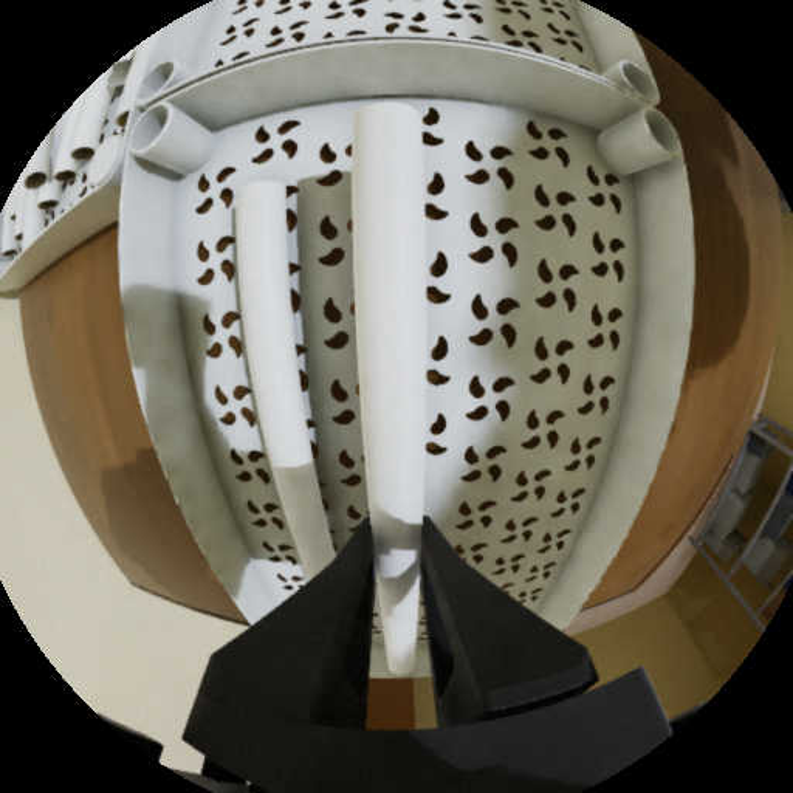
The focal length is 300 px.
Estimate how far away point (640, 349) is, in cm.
10.0
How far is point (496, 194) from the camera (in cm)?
8.5
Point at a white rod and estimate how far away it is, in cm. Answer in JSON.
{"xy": [384, 169], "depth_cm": 5.1}
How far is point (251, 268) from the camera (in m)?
0.078
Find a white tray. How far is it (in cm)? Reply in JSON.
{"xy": [243, 95], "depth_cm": 5.6}
